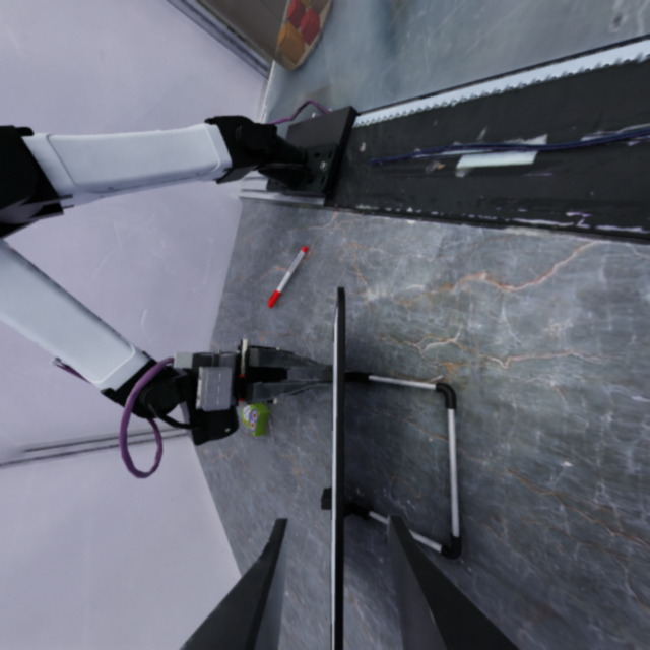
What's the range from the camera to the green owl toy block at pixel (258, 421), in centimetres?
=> Looking through the camera, the green owl toy block at pixel (258, 421) is about 50 centimetres away.
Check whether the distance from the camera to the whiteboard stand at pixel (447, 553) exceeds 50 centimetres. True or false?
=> false
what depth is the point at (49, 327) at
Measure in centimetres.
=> The point at (49, 327) lies at roughly 27 centimetres from the camera.
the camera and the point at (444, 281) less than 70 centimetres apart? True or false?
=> true
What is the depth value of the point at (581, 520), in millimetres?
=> From the lens, the point at (581, 520) is about 193 millimetres away.
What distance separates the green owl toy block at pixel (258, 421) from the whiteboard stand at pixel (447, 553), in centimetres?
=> Measured in 3D, the distance from the green owl toy block at pixel (258, 421) to the whiteboard stand at pixel (447, 553) is 35 centimetres.
